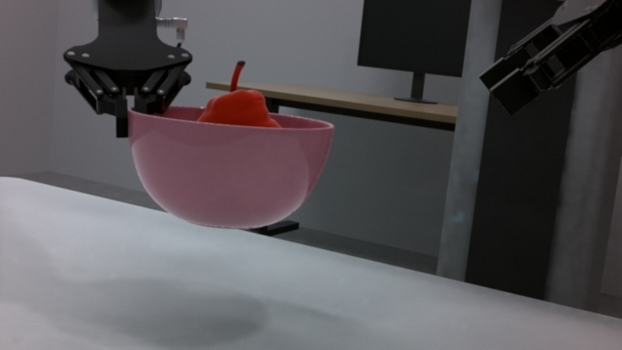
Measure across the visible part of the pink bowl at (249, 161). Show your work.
Real size ≈ 12.5 cm
Edge pixels: (133, 160), (320, 177)
Apparent size = sqrt((320 - 133)^2 + (177 - 160)^2) = 188 px
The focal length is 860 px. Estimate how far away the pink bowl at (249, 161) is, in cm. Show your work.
Distance from the camera = focal length * real size / apparent size = 860 * 12.5 / 188 = 57.2 cm
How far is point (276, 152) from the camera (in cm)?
54.5
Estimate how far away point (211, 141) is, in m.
0.534
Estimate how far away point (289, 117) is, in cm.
66.0
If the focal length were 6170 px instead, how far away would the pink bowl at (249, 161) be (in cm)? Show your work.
Distance from the camera = focal length * real size / apparent size = 6170 * 12.5 / 188 = 410.2 cm
